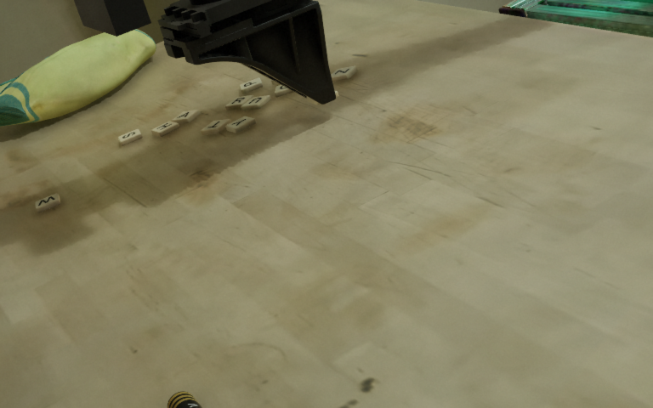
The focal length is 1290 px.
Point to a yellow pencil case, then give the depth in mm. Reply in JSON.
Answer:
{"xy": [90, 76], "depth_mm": 1242}

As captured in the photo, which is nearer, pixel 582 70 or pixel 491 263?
pixel 491 263

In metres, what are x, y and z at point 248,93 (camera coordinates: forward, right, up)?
(1.106, -0.067, 0.095)

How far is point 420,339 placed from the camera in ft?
2.011

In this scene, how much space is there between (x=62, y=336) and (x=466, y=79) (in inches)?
14.07

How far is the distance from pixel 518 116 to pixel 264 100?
0.280 meters

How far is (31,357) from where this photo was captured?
748 mm

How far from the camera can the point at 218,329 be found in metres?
0.698

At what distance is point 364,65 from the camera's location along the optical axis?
106.3 cm

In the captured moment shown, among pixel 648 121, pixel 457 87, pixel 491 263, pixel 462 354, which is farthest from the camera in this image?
pixel 457 87

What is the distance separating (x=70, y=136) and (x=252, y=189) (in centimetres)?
34.6

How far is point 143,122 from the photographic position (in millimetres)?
1133

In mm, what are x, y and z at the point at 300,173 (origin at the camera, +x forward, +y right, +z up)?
(878, -18, 21)

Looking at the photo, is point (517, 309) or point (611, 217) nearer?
point (517, 309)

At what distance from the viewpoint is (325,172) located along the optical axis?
2.833 feet

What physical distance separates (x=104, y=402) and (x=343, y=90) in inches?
16.67

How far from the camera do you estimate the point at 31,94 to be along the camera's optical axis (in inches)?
48.06

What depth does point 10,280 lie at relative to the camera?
0.878 m
